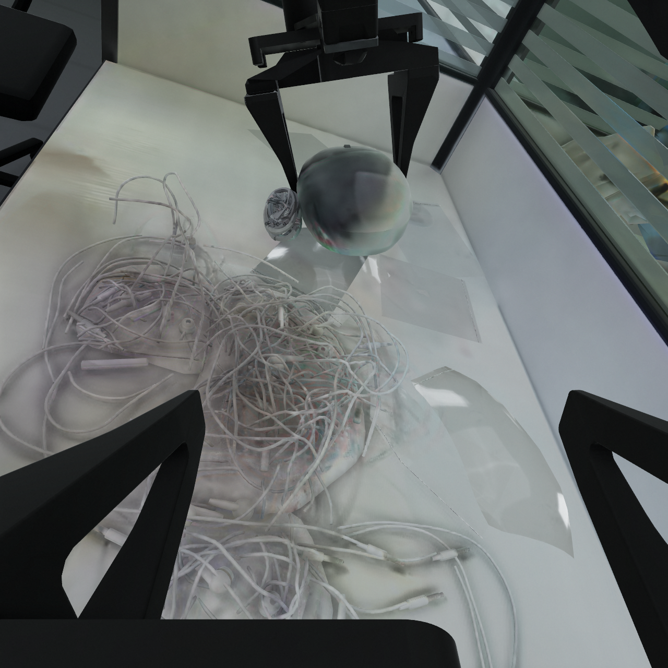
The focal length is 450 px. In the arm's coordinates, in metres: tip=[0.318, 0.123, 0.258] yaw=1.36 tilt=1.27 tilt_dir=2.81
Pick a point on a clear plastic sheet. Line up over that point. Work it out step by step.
Clear plastic sheet: at (503, 445)
Spot straight below the gripper: (245, 580)
Offset right in the image ≈ 0.188 m
Offset up in the image ≈ 0.107 m
Image right, in the arm's axes = (cos(yaw), sin(yaw)) = (cos(1.36), sin(1.36)) = (0.209, 0.978)
Image up, in the arm's axes = (-sin(yaw), cos(yaw)) = (-0.978, 0.209)
Move = offset right * image right + offset up * image up = 0.188 * (0.209, 0.978) + 0.107 * (-0.978, 0.209) = (-0.065, 0.206) m
Goal = tip + move = (0.318, 0.123) + (-0.065, 0.206) = (0.253, 0.329) m
Distance to move = sqrt((-0.065)^2 + 0.206^2) = 0.216 m
Lined up before the move (within 0.02 m)? 0.216 >= 0.02, so no
